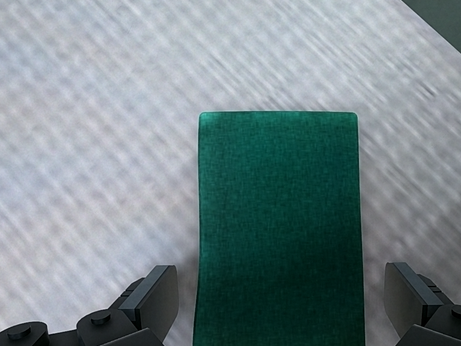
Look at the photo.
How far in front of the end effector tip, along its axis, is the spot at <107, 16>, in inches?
2.5 inches

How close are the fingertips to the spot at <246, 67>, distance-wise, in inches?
4.3 inches

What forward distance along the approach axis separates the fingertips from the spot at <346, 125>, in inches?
0.3 inches

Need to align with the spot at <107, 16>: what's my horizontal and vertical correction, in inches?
3.6 inches left; 4.8 inches up

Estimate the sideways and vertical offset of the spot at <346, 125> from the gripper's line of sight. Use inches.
1.1 inches right; 2.5 inches up

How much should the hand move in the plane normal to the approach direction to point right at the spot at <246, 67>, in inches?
0.7 inches left; 3.7 inches up

